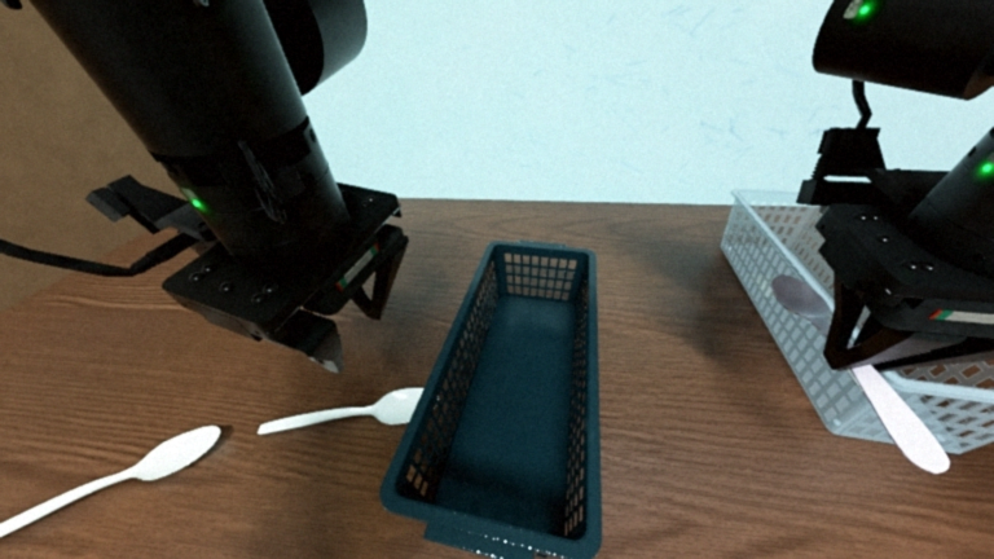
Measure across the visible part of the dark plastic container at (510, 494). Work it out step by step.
True size ~ 13.1 cm
Edge pixels: (419, 399), (598, 399)
Apparent size = 598 - 419 = 179 px
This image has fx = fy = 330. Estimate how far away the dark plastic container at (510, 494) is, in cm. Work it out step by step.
Depth = focal length * true size / apparent size = 330 * 13.1 / 179 = 24.2 cm
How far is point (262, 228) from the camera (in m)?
0.138
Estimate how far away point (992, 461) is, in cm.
27.3
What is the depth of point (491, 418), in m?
0.312
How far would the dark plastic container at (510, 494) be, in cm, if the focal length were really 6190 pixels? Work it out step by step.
Depth = focal length * true size / apparent size = 6190 * 13.1 / 179 = 453.0 cm
